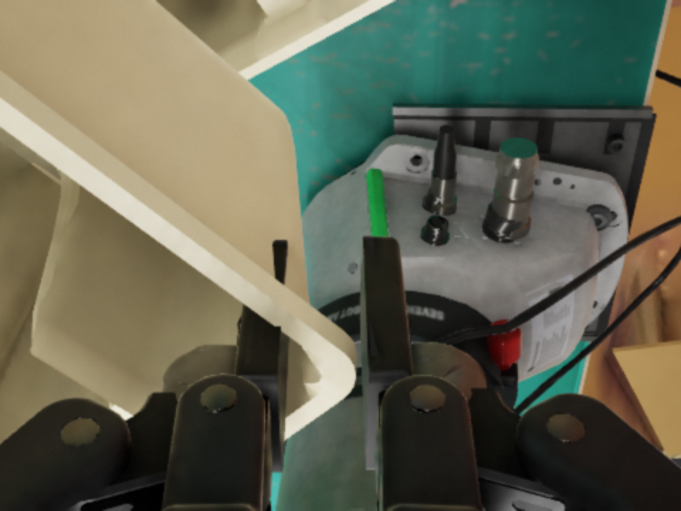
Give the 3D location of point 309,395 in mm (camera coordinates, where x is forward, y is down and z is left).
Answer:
(150, 24, 5)

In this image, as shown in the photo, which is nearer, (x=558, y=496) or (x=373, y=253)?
(x=558, y=496)

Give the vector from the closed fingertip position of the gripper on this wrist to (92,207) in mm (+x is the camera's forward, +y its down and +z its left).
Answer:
(29, -15, 52)

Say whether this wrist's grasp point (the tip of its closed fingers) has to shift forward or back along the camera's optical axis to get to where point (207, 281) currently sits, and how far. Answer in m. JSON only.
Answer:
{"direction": "forward", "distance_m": 0.037}

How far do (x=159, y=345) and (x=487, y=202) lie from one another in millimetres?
402

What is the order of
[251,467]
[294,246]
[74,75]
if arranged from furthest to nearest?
[294,246]
[74,75]
[251,467]

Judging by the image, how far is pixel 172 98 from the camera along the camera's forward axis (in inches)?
6.58

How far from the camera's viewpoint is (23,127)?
0.119m

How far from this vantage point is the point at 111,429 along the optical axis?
4.69 inches

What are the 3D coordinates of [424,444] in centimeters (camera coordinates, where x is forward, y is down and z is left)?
(11.7, 2.5, -1.1)

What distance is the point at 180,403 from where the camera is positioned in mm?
124

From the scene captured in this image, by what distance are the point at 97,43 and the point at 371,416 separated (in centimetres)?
8.2

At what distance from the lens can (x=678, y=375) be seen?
2.219 feet

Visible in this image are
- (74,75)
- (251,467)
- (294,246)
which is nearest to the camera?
(251,467)

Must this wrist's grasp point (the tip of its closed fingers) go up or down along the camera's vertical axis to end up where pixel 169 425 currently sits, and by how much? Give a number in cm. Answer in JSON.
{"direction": "down", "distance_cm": 1.9}

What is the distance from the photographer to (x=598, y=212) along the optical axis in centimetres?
57.3

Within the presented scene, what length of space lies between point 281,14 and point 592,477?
20.9cm

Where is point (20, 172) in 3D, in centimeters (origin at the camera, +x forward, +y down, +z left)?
(23.9, -2.2, 8.6)

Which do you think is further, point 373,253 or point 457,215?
point 457,215

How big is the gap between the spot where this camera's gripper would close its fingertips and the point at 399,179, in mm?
408

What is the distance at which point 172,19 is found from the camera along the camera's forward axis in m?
0.198

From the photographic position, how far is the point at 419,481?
0.112 m

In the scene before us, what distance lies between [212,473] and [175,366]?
28 millimetres

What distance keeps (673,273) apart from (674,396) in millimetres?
230

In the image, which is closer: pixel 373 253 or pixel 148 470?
pixel 148 470

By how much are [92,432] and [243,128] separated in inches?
3.31

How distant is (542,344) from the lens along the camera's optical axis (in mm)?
551
